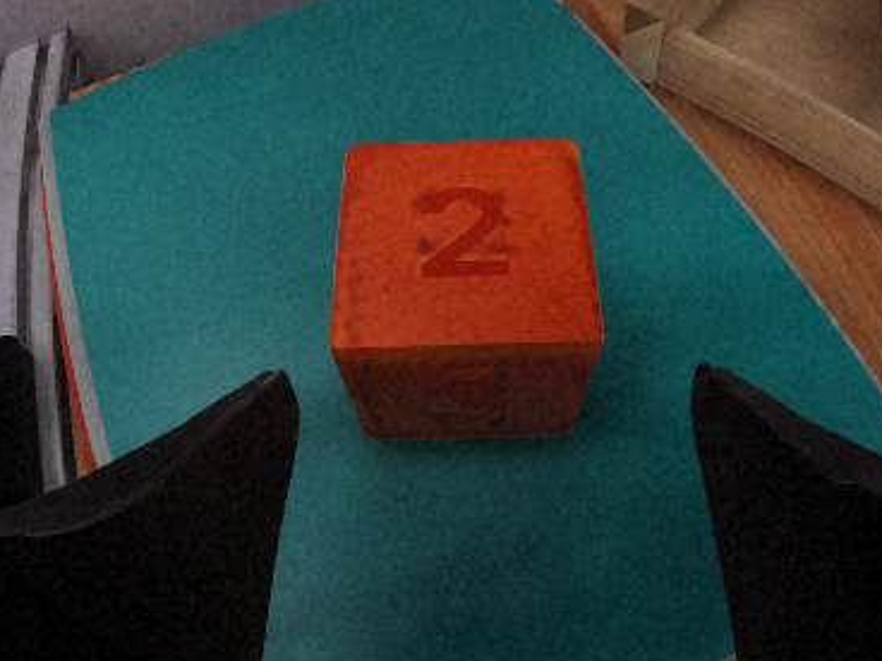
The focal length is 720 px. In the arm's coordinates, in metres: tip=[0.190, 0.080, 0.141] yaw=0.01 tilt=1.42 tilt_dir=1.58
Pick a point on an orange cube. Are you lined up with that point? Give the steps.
Orange cube: at (425, 350)
Going straight down, the gripper lands at: (492, 467)
Offset right in the picture ≈ -0.015 m
Offset up in the picture ≈ 0.008 m
Picture right, in the arm's axes = (cos(yaw), sin(yaw)) = (cos(0.01), sin(0.01)) = (1.000, 0.010)
Picture up, in the arm's axes = (-sin(yaw), cos(yaw)) = (-0.010, 1.000)
Move = offset right * picture right + offset up * picture up = -0.015 * (1.000, 0.010) + 0.008 * (-0.010, 1.000) = (-0.015, 0.008) m
Target = tip + move = (0.190, 0.080) + (-0.015, 0.008) = (0.175, 0.088) m
Length of the move = sqrt((-0.015)^2 + 0.008^2) = 0.017 m
Lined up (within 0.02 m)? 0.017 < 0.02, so yes
